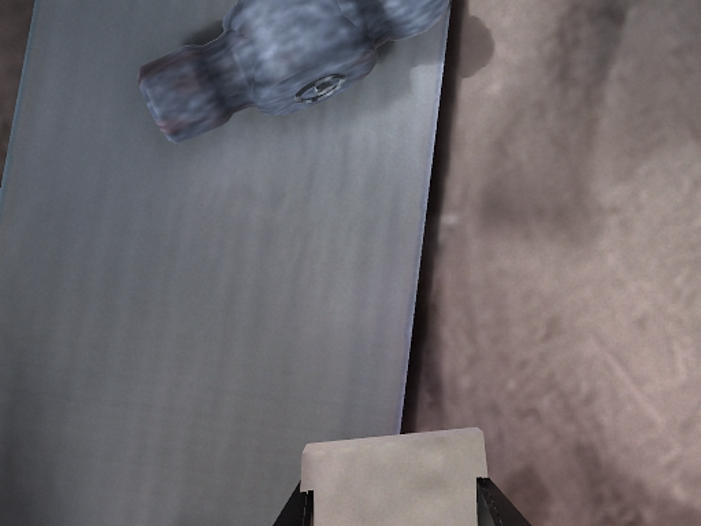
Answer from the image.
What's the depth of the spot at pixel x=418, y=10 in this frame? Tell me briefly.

Estimated at 0.214 metres.

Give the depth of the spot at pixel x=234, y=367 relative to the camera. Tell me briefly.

Somewhere near 0.227 metres.

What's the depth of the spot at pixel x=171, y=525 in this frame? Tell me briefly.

Its depth is about 0.222 metres.

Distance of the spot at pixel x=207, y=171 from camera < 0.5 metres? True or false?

true

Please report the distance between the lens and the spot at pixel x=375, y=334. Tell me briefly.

0.229 metres, roughly.

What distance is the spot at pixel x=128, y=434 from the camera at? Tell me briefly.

Approximately 0.225 metres.

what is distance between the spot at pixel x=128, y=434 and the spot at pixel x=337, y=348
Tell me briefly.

They're about 0.069 metres apart.

